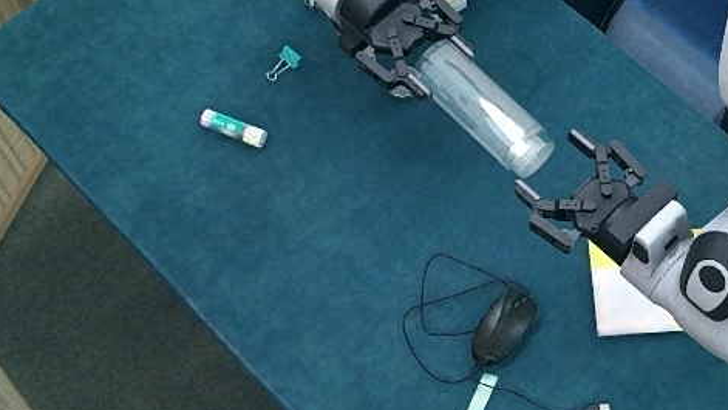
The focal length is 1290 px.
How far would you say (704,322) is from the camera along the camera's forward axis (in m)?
1.398

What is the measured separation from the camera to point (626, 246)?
141.3cm

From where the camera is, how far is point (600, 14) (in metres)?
2.223

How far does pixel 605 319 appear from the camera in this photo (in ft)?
5.474

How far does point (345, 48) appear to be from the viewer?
1.695 m

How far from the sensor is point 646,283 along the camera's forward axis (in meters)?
1.435

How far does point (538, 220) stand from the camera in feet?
4.881

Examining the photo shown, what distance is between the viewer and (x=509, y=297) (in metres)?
1.684

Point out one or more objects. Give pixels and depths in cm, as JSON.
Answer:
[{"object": "clear bottle", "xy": [530, 143], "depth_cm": 152.3}, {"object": "black computer mouse", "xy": [501, 316], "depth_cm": 166.2}]
